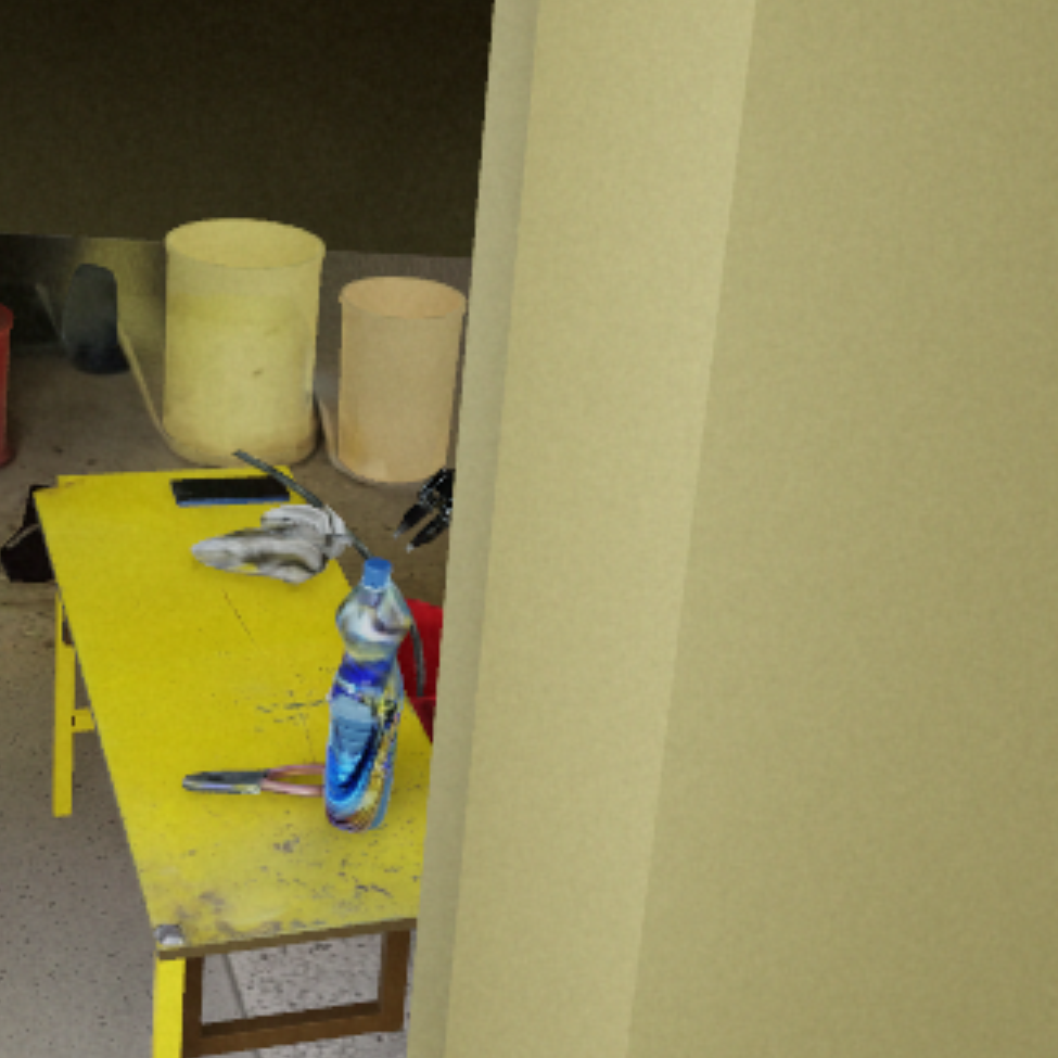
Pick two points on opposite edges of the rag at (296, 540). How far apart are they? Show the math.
Actual size ~ 17.4 cm
Opposite edges: (227, 572), (341, 521)
Apparent size = sqrt((341 - 227)**2 + (572 - 521)**2) = 125 px
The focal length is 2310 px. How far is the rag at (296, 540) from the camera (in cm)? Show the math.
Distance from the camera = focal length * actual size / apparent size = 2310 * 17.4 / 125 = 321.6 cm
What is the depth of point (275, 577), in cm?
301.1
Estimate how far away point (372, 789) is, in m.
2.46
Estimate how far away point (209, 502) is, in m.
3.20
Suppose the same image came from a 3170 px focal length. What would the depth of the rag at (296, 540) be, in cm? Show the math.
Distance from the camera = focal length * actual size / apparent size = 3170 * 17.4 / 125 = 441.3 cm
